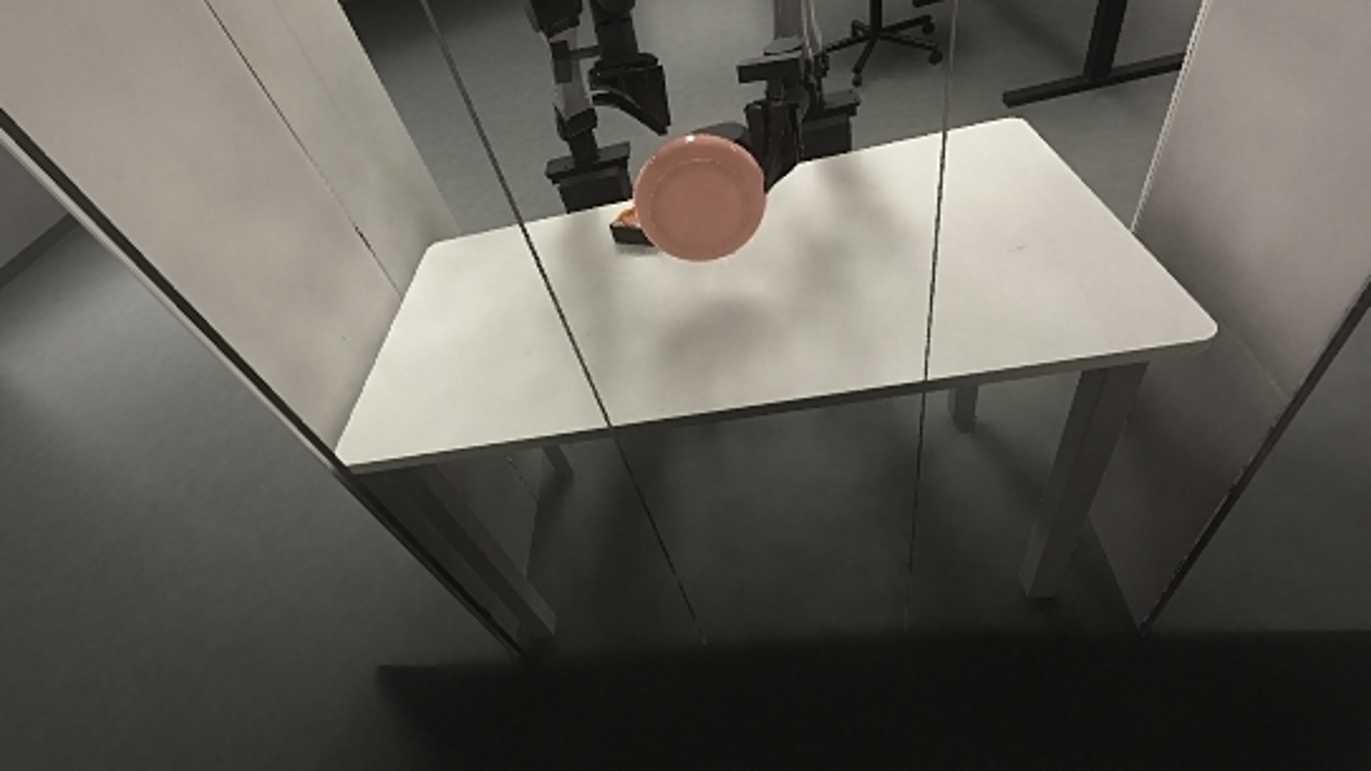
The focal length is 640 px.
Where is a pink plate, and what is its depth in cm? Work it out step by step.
Position in the image: (691, 182)
Endpoints: (654, 244), (746, 151)
Size in pixels = sqrt((746 - 654)**2 + (244 - 151)**2) = 131 px
Actual size ~ 19.0 cm
Depth = focal length * actual size / size in pixels = 640 * 19.0 / 131 = 92.8 cm
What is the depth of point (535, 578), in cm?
160.5
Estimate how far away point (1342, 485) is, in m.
1.282
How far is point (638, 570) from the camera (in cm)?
154.7
